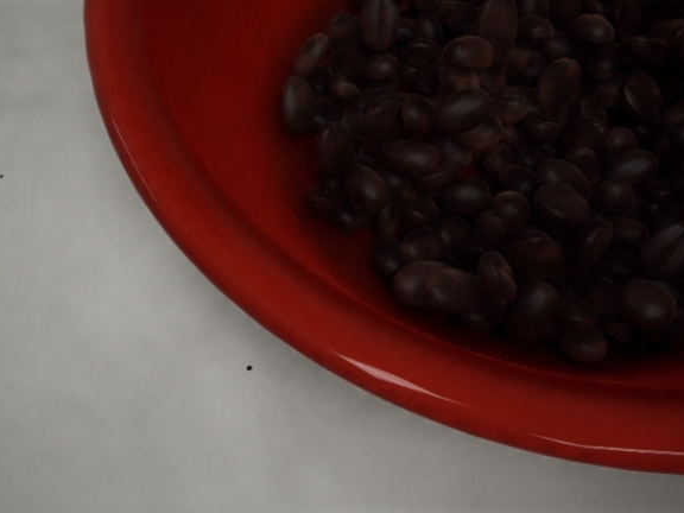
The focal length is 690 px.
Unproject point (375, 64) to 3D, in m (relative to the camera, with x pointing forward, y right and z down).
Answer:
(0.147, 0.007, -0.041)

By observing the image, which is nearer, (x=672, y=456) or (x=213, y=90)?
(x=672, y=456)

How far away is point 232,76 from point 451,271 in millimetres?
57

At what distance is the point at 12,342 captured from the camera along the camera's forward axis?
0.140 metres

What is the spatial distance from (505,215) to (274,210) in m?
0.042

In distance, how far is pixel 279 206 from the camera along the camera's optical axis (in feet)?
0.427

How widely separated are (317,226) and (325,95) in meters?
0.032

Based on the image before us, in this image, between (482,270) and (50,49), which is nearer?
(482,270)

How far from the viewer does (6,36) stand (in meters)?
0.177

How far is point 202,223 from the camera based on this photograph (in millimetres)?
85

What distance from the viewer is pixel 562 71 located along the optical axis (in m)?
0.135

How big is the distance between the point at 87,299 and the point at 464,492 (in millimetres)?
84

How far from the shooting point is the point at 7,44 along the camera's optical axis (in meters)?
0.176

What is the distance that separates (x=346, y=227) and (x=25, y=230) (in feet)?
0.237

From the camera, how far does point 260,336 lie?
137 mm

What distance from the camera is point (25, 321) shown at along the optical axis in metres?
0.142

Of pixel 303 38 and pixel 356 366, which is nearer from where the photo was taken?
pixel 356 366

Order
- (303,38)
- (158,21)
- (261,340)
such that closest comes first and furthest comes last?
(158,21) < (261,340) < (303,38)

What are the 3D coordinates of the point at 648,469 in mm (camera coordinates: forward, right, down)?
(71, 31, 22)

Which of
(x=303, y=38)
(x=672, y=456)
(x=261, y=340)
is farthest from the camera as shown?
(x=303, y=38)

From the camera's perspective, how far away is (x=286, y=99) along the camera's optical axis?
139 mm

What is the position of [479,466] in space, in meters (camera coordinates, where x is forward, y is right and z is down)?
(0.124, 0.025, 0.038)

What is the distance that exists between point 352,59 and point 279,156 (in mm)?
30
